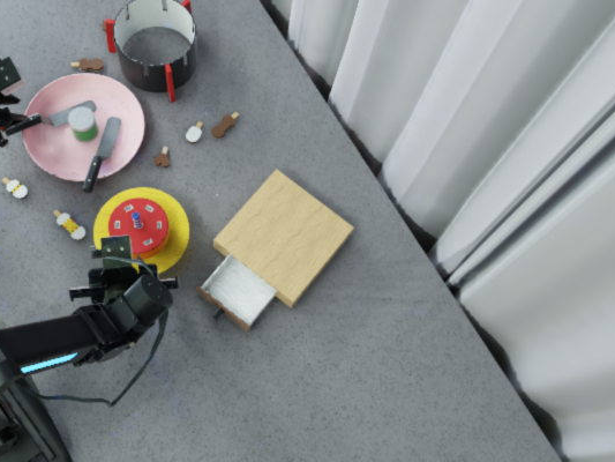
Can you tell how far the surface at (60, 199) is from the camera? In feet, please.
approx. 4.8 feet
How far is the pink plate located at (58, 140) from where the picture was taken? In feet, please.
approx. 4.9 feet
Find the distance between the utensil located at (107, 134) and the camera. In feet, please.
approx. 5.0 feet
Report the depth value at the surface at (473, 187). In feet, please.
approx. 4.6 feet
